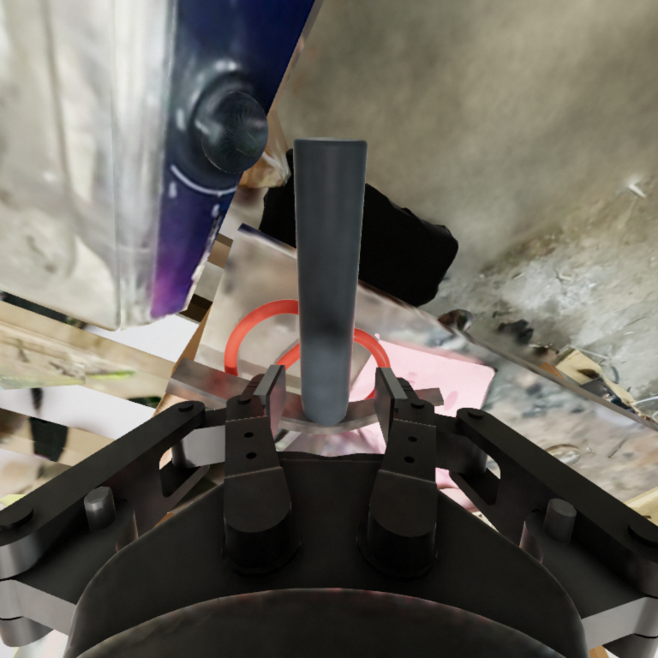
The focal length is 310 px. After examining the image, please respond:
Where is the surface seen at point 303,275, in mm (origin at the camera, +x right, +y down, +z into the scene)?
(-12, -25, 147)

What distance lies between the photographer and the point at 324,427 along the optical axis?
0.204 m

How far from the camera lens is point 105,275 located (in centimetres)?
17.4

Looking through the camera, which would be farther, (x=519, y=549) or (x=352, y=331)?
(x=352, y=331)

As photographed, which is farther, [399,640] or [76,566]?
[76,566]

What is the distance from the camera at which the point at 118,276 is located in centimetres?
17.6

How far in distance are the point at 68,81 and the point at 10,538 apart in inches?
5.98

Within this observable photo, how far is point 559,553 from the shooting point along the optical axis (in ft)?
0.215

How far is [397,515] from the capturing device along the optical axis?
5.5cm

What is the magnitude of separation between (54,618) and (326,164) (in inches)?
5.44

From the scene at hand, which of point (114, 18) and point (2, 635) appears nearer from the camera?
point (2, 635)

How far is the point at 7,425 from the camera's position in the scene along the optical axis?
0.293 metres

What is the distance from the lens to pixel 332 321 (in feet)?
0.515

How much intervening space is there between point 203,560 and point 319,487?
0.027m

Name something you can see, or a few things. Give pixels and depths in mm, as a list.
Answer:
- dark handled hammer [335, 158]: 116 mm
- red handled scissors [264, 311]: 187 mm

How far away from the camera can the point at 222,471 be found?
274 mm

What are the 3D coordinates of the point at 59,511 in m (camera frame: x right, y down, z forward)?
(-0.055, 0.037, 0.064)

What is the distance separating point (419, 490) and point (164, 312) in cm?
20.9
